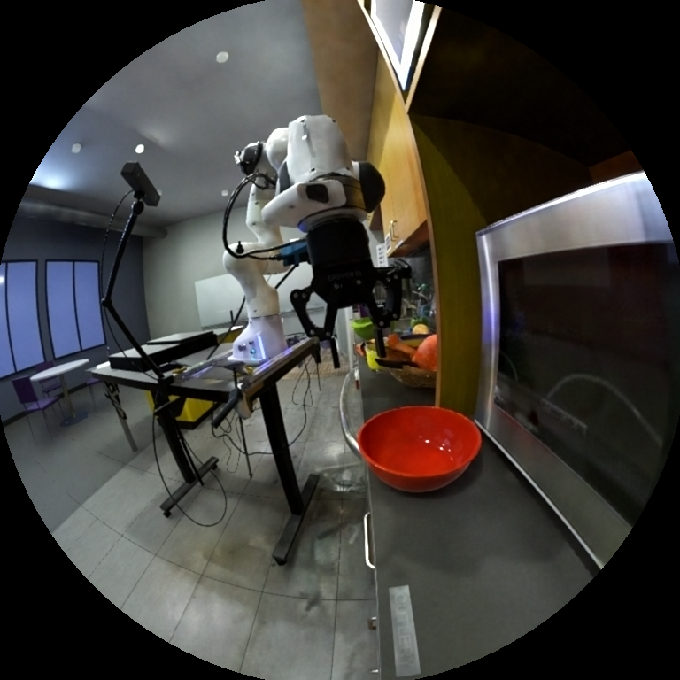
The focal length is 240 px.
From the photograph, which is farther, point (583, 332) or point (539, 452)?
point (539, 452)

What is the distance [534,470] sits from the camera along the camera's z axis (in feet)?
0.496

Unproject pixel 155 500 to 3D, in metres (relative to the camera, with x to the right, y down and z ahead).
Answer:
(-1.165, 1.014, 0.948)

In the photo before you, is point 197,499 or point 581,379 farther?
point 197,499

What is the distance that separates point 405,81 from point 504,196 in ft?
0.798

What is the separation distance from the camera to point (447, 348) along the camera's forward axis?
325 millimetres

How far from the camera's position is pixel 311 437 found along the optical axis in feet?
5.828

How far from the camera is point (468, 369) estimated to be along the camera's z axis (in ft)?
1.082

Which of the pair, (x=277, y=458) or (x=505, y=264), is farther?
(x=277, y=458)

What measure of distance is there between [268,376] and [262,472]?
1.141 metres

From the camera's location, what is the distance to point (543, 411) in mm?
153

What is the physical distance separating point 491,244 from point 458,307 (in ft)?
0.381

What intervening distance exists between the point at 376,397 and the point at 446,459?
0.752ft

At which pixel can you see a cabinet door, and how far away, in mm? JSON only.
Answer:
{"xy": [389, 122], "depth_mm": 906}

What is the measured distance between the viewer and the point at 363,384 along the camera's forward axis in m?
0.543

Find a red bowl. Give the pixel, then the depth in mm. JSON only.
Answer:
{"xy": [435, 450], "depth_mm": 273}

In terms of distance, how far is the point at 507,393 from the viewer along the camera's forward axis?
0.212 metres

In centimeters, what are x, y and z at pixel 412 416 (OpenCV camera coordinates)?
(9.9, 10.5, 30.8)

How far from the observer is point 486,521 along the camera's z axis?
14.8 centimetres
